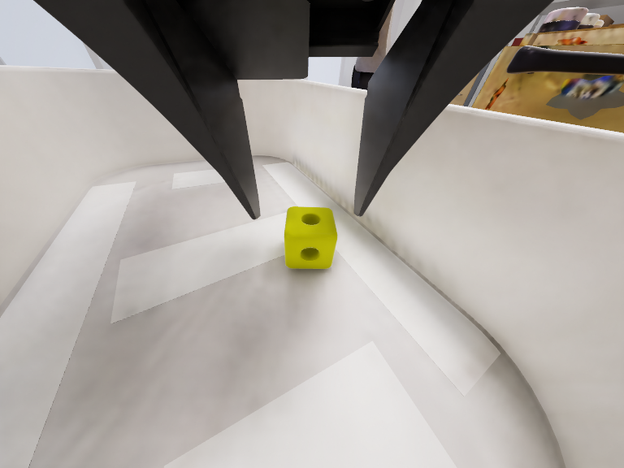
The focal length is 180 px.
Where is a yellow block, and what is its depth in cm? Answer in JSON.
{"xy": [305, 227], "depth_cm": 11.3}
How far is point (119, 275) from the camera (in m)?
0.116
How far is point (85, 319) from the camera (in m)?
0.096
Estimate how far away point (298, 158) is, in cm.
26.0
